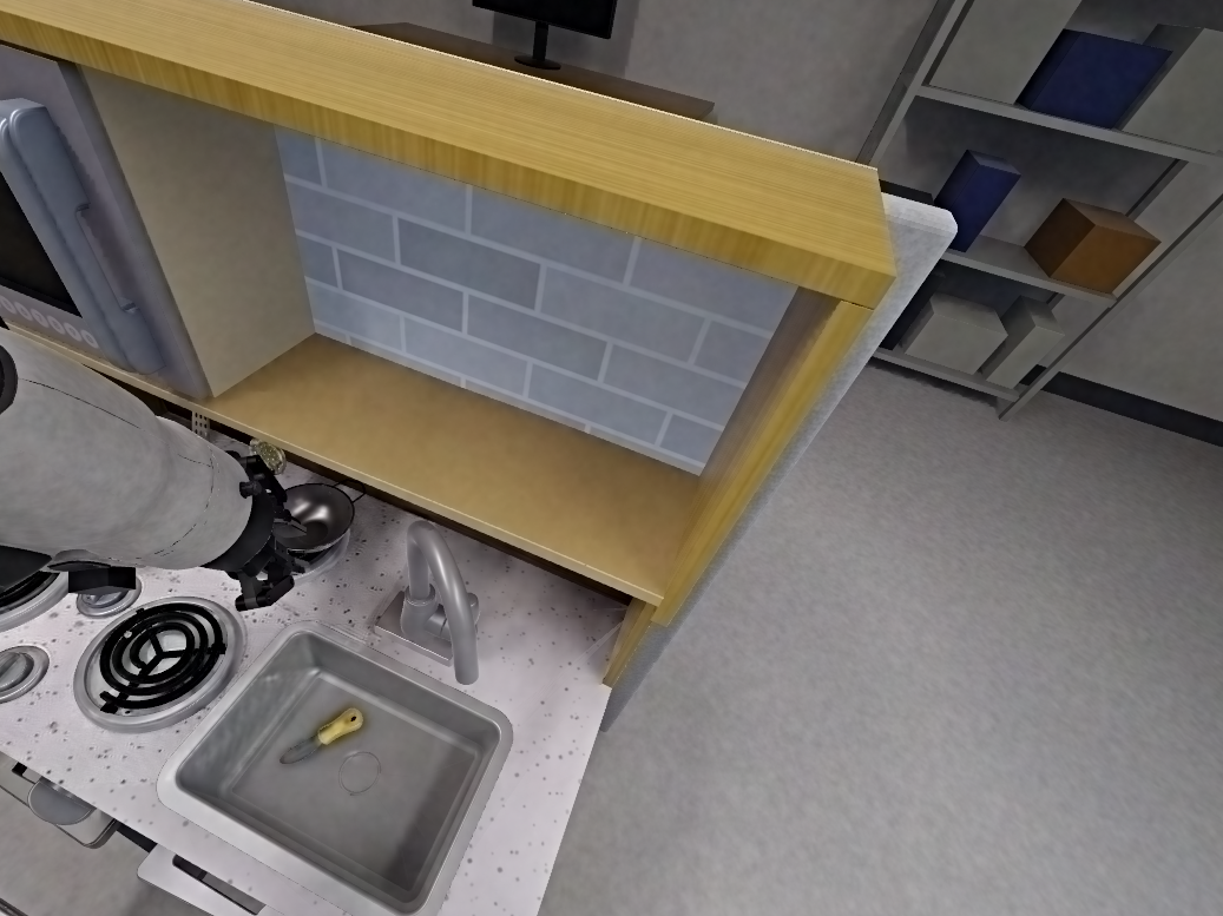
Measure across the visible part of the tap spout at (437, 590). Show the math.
Real size: about 13.0 cm
Edges: (411, 524), (474, 682)
Apparent size = sqrt((474 - 411)^2 + (682 - 524)^2) = 170 px
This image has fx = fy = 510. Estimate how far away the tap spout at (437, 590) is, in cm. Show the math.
Distance = focal length * real size / apparent size = 510 * 13.0 / 170 = 39.0 cm
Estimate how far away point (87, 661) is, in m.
0.471
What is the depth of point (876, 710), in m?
1.238
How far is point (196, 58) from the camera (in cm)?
22.4
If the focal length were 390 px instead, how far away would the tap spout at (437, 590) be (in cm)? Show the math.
Distance = focal length * real size / apparent size = 390 * 13.0 / 170 = 29.8 cm
